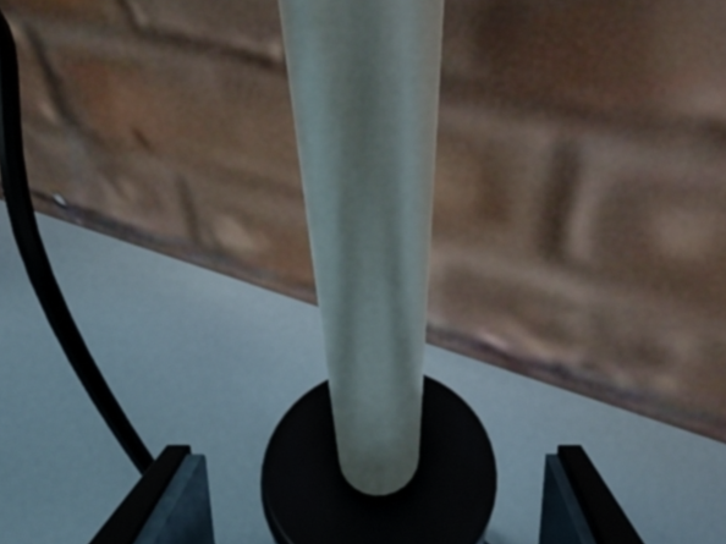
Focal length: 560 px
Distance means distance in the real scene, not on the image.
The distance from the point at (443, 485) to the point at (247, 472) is 6.3 in.
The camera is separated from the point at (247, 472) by 8.6 in.
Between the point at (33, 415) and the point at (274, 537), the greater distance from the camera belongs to the point at (33, 415).
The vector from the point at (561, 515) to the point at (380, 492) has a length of 1.3 in.
